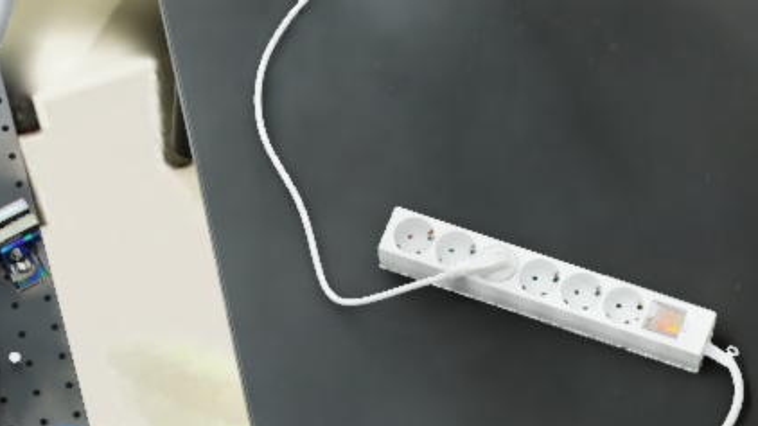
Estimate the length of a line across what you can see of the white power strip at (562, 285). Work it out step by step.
True span: about 5.8 cm
Edges: (550, 323), (570, 264)
Span in pixels = sqrt((570 - 550)^2 + (323 - 264)^2) = 62 px
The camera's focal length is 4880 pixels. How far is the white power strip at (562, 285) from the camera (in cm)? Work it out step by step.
Distance from the camera = focal length * true span / span in pixels = 4880 * 5.8 / 62 = 456.5 cm
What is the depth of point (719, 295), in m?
4.606
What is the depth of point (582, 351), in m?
4.580
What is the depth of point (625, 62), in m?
4.715
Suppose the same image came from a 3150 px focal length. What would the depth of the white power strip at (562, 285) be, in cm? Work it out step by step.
Distance from the camera = focal length * true span / span in pixels = 3150 * 5.8 / 62 = 294.7 cm
